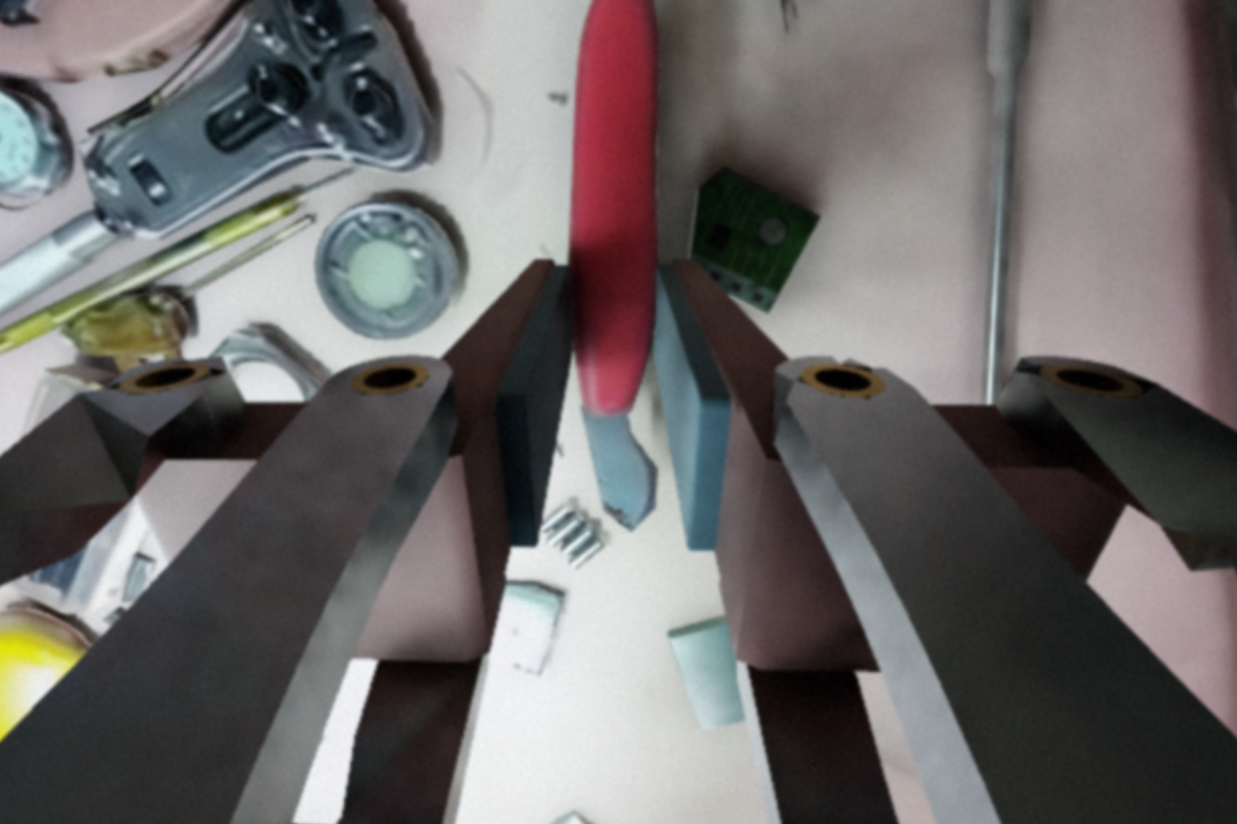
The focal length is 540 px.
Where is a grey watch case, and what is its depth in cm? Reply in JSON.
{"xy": [375, 296], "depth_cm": 12.7}
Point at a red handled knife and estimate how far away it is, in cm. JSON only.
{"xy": [622, 98], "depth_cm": 9.8}
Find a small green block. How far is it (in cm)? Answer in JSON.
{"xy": [752, 241], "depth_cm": 12.3}
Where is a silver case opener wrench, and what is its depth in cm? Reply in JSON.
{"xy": [225, 136], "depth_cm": 12.0}
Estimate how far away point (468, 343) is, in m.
0.064
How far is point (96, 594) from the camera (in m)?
0.145
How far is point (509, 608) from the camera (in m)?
0.145
